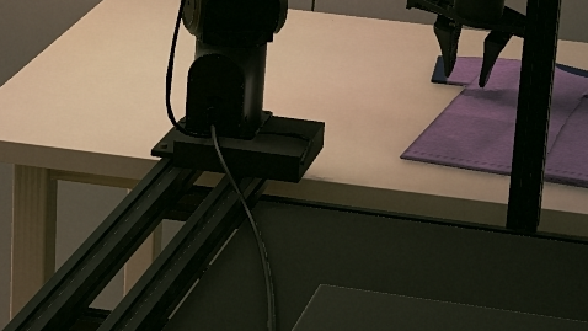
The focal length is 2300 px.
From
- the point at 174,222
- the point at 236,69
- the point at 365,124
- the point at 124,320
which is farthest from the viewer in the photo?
the point at 174,222

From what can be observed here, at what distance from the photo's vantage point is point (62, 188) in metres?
3.159

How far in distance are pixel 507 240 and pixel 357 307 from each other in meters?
0.394

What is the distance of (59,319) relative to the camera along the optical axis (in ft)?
6.336

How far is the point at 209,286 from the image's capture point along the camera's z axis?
6.752 ft

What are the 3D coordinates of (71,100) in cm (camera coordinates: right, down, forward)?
(-24.8, -7.3, 258.0)

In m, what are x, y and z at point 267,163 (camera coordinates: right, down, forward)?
(-0.026, -0.002, 2.256)

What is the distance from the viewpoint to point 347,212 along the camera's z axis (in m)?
2.259

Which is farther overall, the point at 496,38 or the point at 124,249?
the point at 496,38

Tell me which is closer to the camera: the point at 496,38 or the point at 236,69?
the point at 236,69

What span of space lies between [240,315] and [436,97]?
0.735 metres

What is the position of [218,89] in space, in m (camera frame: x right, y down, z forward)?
(-0.075, -0.075, 2.276)

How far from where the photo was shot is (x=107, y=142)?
8.041 feet

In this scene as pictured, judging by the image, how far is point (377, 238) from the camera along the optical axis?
2196 millimetres

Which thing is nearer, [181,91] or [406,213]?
[406,213]

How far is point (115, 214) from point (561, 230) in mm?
479

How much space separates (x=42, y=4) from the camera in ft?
10.081

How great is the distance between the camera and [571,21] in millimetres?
3077

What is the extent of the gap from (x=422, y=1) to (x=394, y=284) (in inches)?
24.66

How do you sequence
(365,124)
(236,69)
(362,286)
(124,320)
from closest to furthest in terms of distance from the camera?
(124,320)
(362,286)
(236,69)
(365,124)

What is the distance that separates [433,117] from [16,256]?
19.36 inches

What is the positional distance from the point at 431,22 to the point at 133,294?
121.9 centimetres

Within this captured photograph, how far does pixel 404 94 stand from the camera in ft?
8.782
